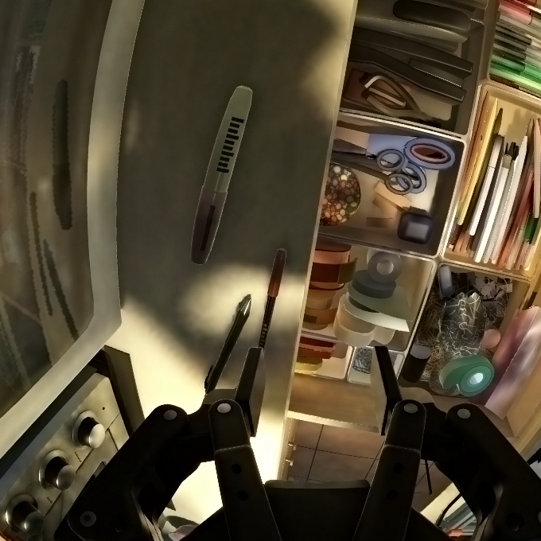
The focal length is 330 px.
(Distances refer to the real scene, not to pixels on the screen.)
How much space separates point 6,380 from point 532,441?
60.8 cm

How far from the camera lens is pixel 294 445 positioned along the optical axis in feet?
2.592

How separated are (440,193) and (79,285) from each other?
16.62 inches

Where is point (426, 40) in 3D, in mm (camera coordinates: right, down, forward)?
(179, -281, 303)

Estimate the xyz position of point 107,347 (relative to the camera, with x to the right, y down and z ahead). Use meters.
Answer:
(-0.200, 0.092, 0.368)

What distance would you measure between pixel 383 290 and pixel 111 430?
39.0 centimetres

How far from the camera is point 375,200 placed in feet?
1.374

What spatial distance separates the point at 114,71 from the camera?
195 mm

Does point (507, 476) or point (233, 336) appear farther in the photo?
point (233, 336)

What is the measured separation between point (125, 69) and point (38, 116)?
0.297 feet

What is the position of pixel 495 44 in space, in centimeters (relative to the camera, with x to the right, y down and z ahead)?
(26.0, -27.7, 27.0)

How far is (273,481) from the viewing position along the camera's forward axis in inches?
3.30

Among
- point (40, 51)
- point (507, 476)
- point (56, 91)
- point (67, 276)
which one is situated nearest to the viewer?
point (507, 476)

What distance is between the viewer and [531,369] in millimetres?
366

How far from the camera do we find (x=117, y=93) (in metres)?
0.209

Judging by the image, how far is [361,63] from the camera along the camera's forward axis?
1.050 feet

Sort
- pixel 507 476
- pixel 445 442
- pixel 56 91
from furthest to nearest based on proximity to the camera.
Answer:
pixel 56 91 → pixel 445 442 → pixel 507 476

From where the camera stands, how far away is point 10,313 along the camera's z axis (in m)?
0.162

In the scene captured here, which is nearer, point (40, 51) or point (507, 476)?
point (507, 476)

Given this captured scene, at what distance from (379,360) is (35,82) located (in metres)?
0.226

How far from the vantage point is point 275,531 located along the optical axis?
6.3 cm

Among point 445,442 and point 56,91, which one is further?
point 56,91

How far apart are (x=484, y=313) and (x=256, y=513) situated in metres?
0.421
